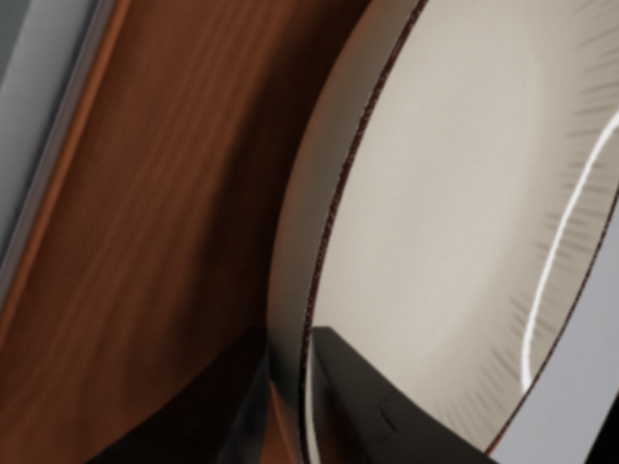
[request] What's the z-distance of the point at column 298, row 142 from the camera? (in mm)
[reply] About 177 mm from the camera.
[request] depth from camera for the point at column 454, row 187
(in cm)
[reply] Somewhere near 21.6 cm.
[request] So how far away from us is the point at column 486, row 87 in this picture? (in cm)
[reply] The point at column 486, row 87 sits about 21.0 cm away.
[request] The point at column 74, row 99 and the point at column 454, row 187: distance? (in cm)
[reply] Somewhere around 12.5 cm.
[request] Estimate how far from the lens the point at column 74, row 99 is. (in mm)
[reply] I'd say 122 mm.
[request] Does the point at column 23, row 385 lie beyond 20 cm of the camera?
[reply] no
